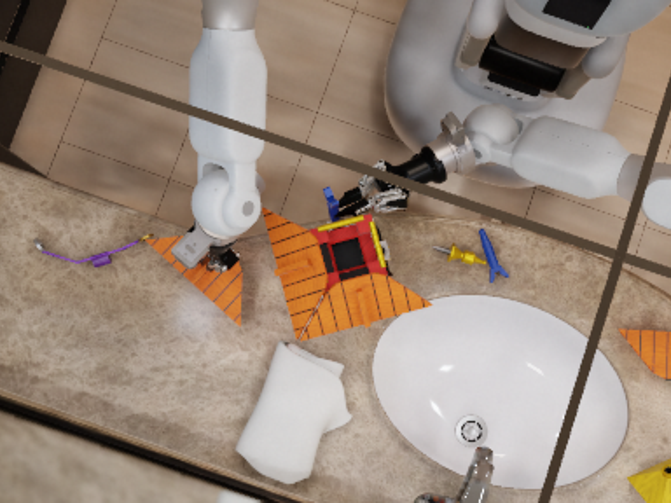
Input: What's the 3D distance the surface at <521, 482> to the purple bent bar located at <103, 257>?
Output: about 2.8ft
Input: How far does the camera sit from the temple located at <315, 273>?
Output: about 5.3ft
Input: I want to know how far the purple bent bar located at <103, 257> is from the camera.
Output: about 5.9ft
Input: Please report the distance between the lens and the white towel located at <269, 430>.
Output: about 5.7ft
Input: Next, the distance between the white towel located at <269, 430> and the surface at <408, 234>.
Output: about 1.4ft
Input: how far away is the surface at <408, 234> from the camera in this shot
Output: about 6.0ft
